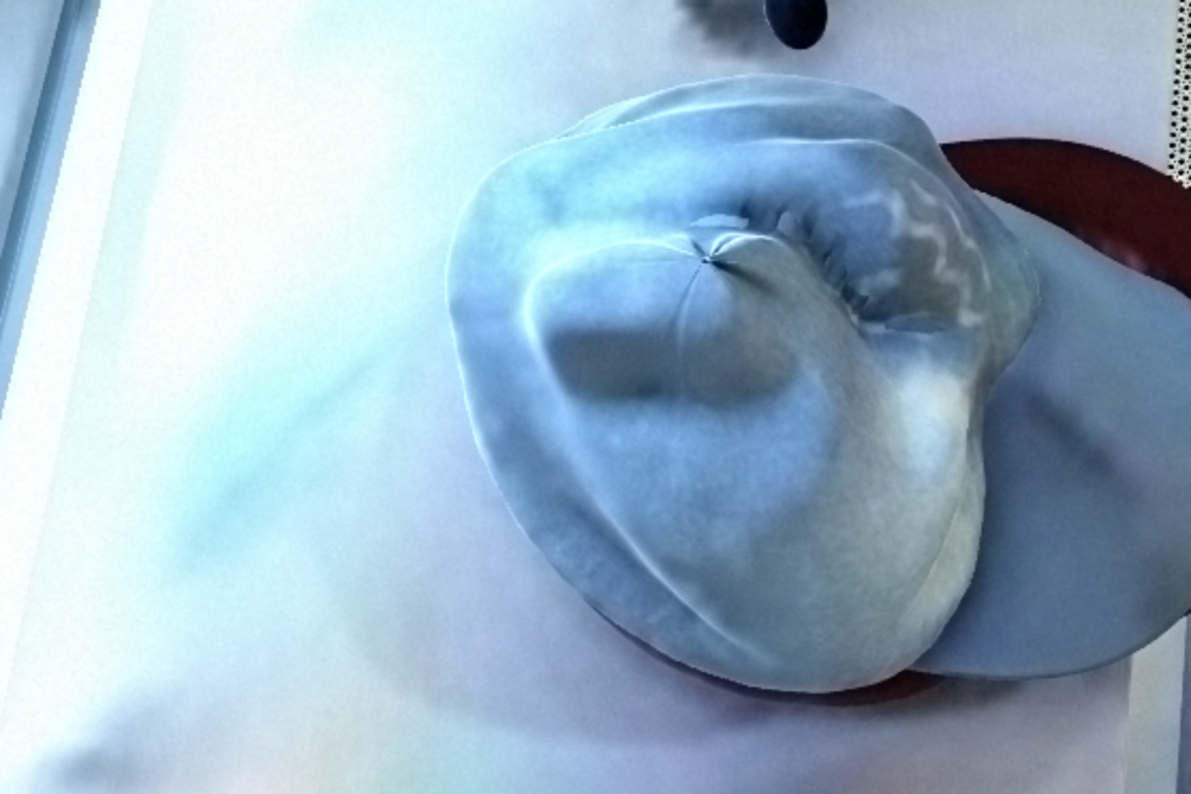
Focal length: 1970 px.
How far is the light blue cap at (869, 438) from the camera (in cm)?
60.5
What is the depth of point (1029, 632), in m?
0.608
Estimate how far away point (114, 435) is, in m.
0.731
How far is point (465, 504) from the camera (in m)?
0.701
